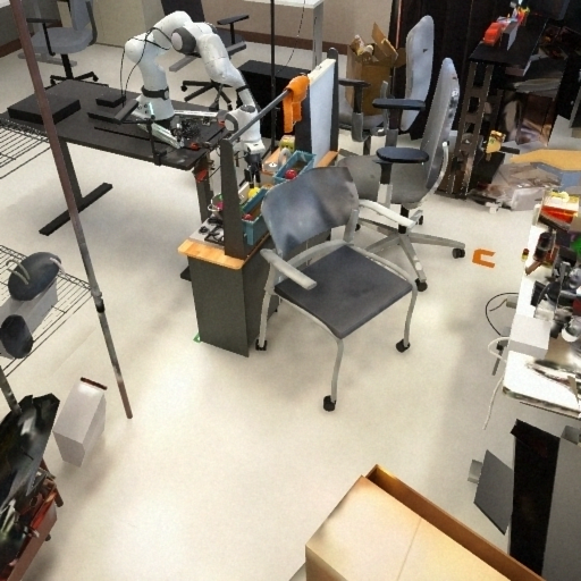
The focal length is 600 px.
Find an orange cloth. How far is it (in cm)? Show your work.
Position in the image: (292, 101)
Opposite edges: (285, 132), (298, 76)
Span in the image = sqrt((298 - 285)**2 + (132 - 76)**2) = 57 px
Physical span ~ 23.8 cm
Depth = focal length * physical span / span in the image = 600 * 23.8 / 57 = 250.5 cm
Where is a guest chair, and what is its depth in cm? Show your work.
Position in the image: (336, 289)
Opposite edges: (333, 410), (341, 166)
Span in the image = sqrt((341 - 333)**2 + (410 - 166)**2) = 244 px
Physical span ~ 103.2 cm
Depth = focal length * physical span / span in the image = 600 * 103.2 / 244 = 253.8 cm
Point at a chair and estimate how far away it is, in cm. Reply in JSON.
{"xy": [420, 87], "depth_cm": 361.5}
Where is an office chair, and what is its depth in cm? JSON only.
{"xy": [382, 183], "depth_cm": 282.8}
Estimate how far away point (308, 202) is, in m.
2.54
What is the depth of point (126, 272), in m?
3.29
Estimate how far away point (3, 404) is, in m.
2.60
